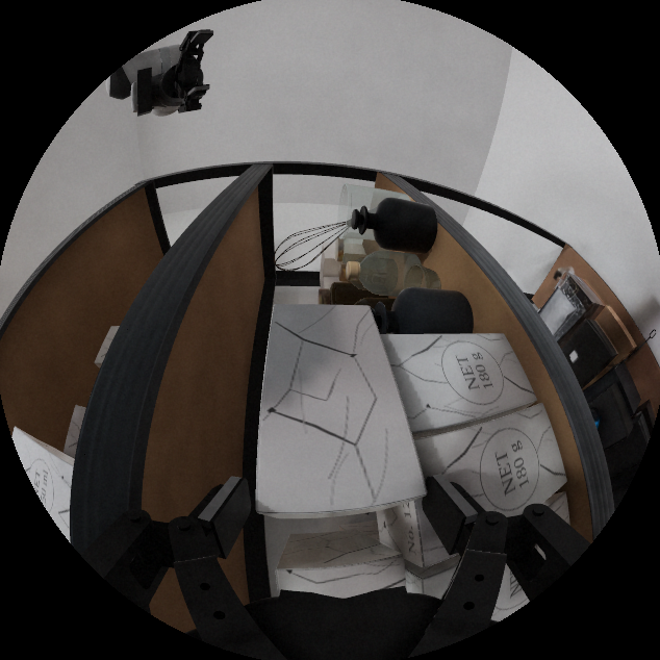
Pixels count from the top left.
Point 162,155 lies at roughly 98.1 cm from the camera.
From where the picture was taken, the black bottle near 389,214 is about 29.0 cm away.
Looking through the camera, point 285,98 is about 87.8 cm away.
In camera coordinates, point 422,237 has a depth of 30.3 cm.
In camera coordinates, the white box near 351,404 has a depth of 11.7 cm.
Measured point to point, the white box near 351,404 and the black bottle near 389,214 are 27.4 cm apart.
